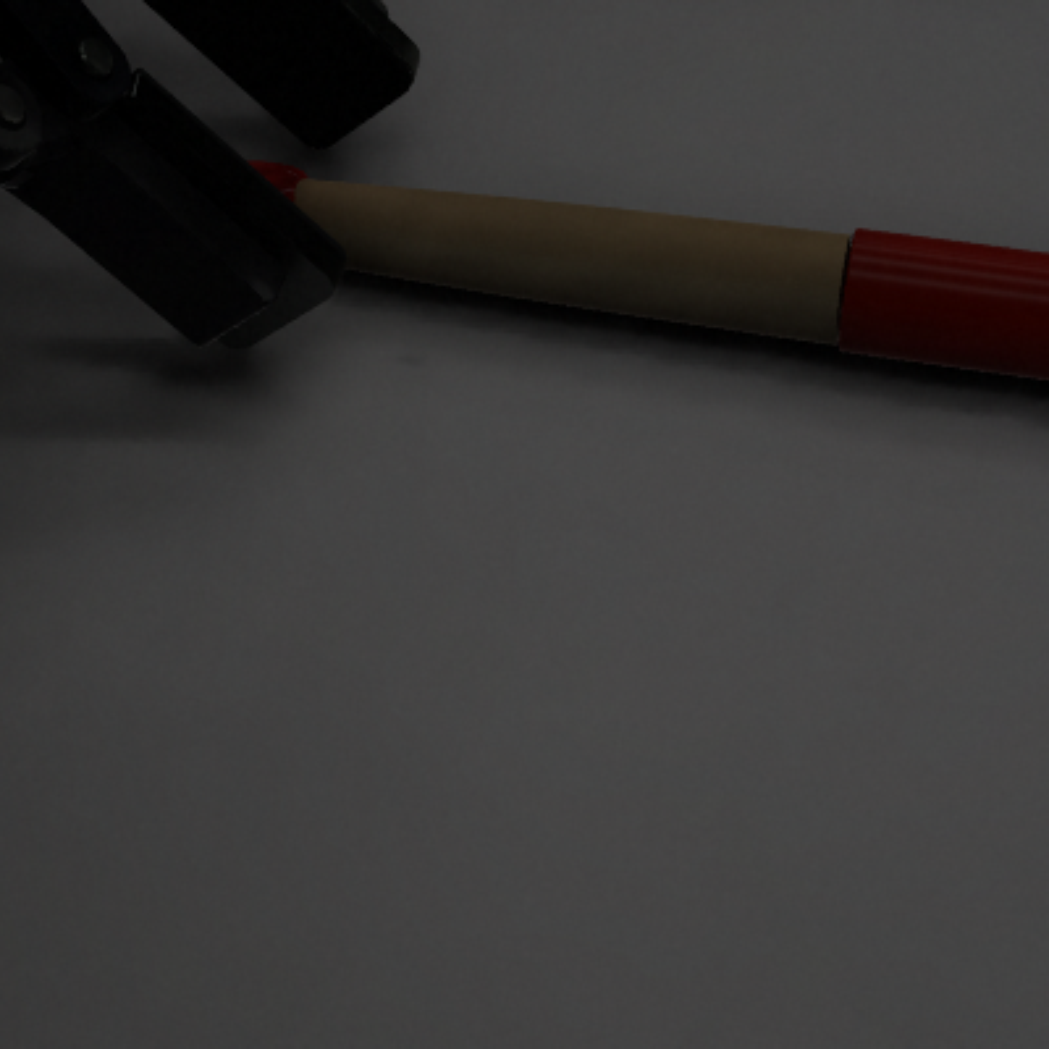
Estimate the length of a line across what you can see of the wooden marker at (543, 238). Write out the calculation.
True size ≈ 1.3 cm
Edge pixels: (535, 301), (549, 202)
Size in the image = √((549 − 535)² + (301 − 202)²) = 100 px
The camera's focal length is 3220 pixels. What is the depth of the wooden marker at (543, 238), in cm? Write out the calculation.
Depth = focal length × true size ÷ size in the image = 3220 × 1.3 ÷ 100 = 41.9 cm
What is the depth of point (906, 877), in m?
0.364
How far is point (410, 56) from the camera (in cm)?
43.7
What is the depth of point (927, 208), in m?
0.451
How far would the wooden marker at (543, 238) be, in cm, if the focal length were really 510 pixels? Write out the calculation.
Depth = focal length × true size ÷ size in the image = 510 × 1.3 ÷ 100 = 6.6 cm
